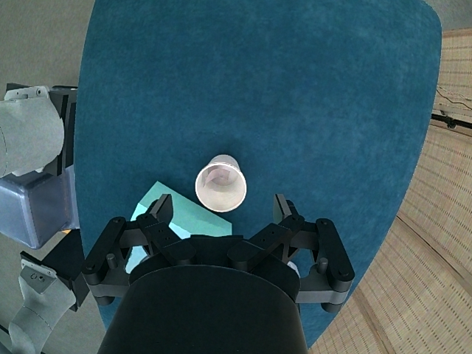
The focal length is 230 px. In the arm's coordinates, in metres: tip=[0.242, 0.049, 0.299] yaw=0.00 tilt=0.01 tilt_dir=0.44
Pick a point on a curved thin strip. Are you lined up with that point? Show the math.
Curved thin strip: pixel (218, 174)
Going straight down, the gripper lands at: (228, 147)
Gap right in the picture ≈ -0.016 m
Gap up in the picture ≈ -0.042 m
Picture right, in the arm's axes = (cos(yaw), sin(yaw)) = (cos(0.00), sin(0.00)) = (1.000, 0.000)
Picture up, in the arm's axes = (-sin(yaw), cos(yaw)) = (0.000, 1.000)
Move = gap right · picture right + gap up · picture up = -0.016 · (1.000, 0.000) + (-0.042) · (0.000, 1.000) = (-0.016, -0.042) m
Goal = tip + move = (0.242, 0.049) + (-0.016, -0.042) = (0.226, 0.007) m
Distance to move = √((-0.016)² + (-0.042)²) = 0.045 m
Lined up (within 0.02 m)? 0.045 ≥ 0.02, so no
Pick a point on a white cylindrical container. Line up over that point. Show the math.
White cylindrical container: pixel (220, 198)
Going straight down, the gripper lands at: (228, 147)
Gap right in the picture ≈ -0.012 m
Gap up in the picture ≈ -0.068 m
Picture right, in the arm's axes = (cos(yaw), sin(yaw)) = (cos(0.00), sin(0.00)) = (1.000, 0.000)
Picture up, in the arm's axes = (-sin(yaw), cos(yaw)) = (0.000, 1.000)
Move = gap right · picture right + gap up · picture up = -0.012 · (1.000, 0.000) + (-0.068) · (0.000, 1.000) = (-0.012, -0.068) m
Goal = tip + move = (0.242, 0.049) + (-0.012, -0.068) = (0.230, -0.019) m
Distance to move = √((-0.012)² + (-0.068)²) = 0.069 m
Lined up already (within 0.02 m)? 0.069 ≥ 0.02, so no
